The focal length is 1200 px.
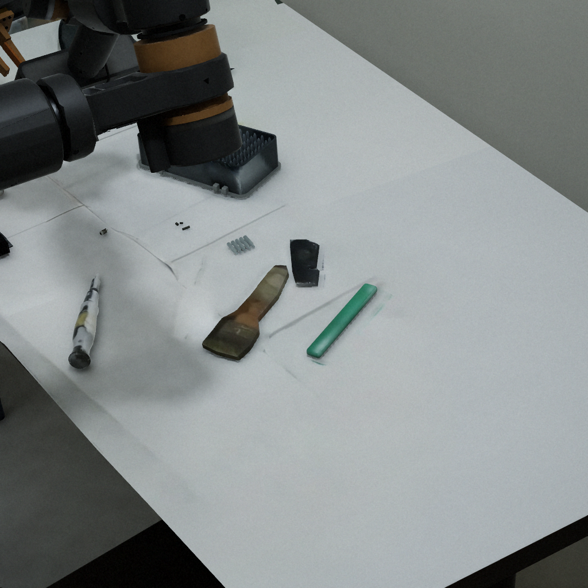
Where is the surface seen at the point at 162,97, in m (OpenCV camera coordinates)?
(-0.101, -0.150, 0.917)

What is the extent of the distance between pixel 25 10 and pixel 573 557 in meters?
1.33

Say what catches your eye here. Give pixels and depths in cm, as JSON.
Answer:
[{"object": "paint brush", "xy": [230, 333], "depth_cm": 126.0}]

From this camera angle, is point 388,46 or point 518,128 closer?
point 518,128

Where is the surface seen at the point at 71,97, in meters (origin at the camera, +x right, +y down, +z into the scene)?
(-0.162, -0.143, 0.877)

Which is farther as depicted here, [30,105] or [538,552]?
[538,552]

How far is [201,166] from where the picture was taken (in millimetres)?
1500

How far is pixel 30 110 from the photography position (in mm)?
858

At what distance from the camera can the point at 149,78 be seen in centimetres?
91.1

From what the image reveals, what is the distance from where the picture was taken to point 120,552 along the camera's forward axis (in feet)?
5.14

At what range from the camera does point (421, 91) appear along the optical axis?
78.92 inches

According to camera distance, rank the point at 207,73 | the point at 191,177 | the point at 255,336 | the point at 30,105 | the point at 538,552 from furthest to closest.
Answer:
1. the point at 191,177
2. the point at 255,336
3. the point at 538,552
4. the point at 207,73
5. the point at 30,105

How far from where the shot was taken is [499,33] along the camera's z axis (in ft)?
5.91

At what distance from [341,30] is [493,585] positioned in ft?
4.11

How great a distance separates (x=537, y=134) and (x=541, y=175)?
6.7cm

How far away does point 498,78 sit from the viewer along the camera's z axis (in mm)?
1843

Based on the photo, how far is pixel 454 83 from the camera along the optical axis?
1.93 metres

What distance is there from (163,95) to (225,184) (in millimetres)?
576
